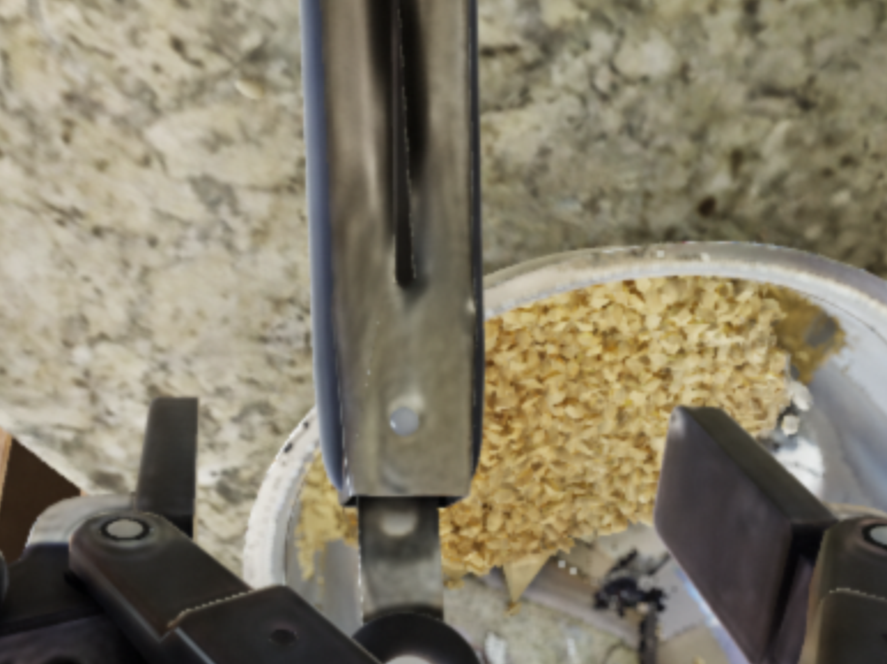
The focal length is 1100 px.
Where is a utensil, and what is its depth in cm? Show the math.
Position in the image: (423, 148)
Edges: (310, 316), (484, 312)
Size in the image = √((484 − 310)² + (316 − 312)²) = 174 px
Actual size ≈ 2.8 cm
Distance from the camera = focal length × actual size ÷ size in the image = 1100 × 2.8 ÷ 174 = 17.7 cm
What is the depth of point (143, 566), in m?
0.109
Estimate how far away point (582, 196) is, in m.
0.362
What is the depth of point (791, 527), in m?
0.129
